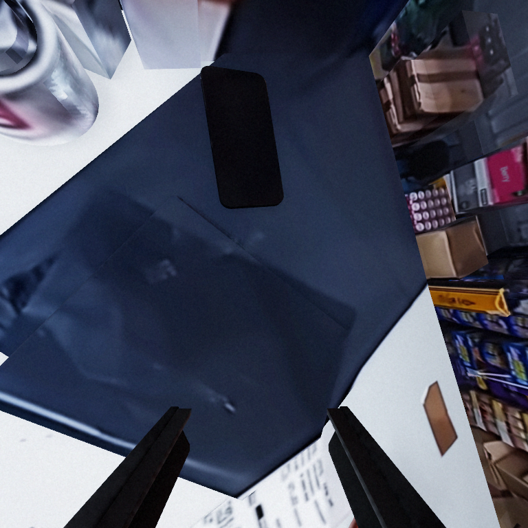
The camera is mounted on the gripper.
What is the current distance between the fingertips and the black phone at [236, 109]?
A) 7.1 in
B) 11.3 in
B

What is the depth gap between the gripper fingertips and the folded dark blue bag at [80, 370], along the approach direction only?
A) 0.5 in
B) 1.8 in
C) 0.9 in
B

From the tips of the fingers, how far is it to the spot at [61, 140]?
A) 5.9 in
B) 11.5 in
B

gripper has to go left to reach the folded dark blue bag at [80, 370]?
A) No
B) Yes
B

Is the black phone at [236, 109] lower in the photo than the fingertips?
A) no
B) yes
A

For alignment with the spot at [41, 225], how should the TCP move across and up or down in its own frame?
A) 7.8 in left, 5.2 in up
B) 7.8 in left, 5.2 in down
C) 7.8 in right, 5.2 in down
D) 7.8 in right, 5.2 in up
A

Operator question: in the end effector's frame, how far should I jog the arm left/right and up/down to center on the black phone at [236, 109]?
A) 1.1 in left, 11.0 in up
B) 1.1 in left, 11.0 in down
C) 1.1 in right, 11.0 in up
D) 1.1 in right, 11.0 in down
A

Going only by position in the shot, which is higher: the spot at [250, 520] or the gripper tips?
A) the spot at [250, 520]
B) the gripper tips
B

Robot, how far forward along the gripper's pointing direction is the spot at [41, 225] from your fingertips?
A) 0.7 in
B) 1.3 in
B

